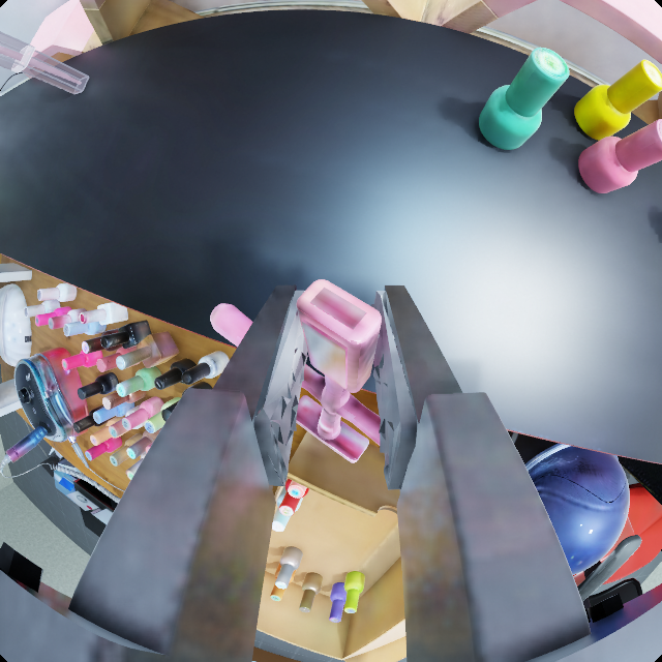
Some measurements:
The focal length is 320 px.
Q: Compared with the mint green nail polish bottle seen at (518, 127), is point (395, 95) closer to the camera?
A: No
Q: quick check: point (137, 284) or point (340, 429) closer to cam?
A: Point (340, 429)
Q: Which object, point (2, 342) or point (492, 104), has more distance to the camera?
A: Point (2, 342)
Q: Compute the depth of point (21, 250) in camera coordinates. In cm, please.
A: 23.3 centimeters
